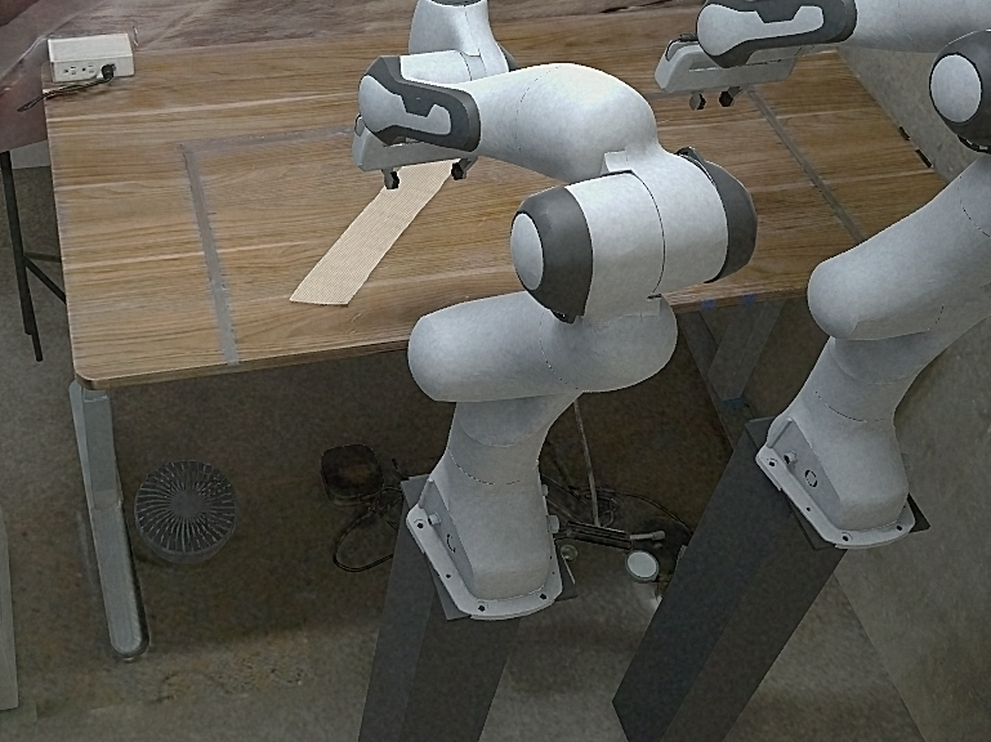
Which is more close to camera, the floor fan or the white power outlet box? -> The white power outlet box
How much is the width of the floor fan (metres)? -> 0.21 meters
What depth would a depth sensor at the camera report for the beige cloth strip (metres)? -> 2.06 meters
